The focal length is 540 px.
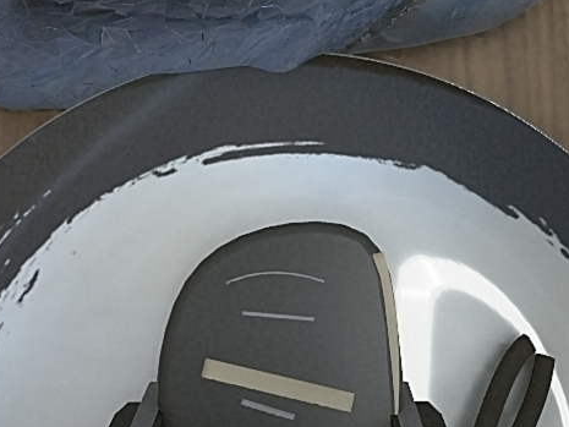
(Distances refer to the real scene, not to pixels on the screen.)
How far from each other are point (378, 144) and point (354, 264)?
0.063 metres

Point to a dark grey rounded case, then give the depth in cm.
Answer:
[308, 370], 12.4 cm

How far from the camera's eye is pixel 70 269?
0.580 ft

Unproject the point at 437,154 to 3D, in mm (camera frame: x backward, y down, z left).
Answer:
(-177, -18, -50)

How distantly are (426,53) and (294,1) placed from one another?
0.195ft

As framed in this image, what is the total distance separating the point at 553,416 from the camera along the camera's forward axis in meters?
0.164

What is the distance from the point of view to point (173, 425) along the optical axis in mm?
122

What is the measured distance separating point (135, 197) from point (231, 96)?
0.149ft

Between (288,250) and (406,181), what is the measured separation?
0.065 meters

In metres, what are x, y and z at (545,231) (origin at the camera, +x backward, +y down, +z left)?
(-0.171, 0.007, -0.083)

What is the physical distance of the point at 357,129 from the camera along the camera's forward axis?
17.9 cm

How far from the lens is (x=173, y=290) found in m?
0.176

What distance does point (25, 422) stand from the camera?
0.168 metres

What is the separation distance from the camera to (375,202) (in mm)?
180

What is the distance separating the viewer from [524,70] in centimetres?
19.3
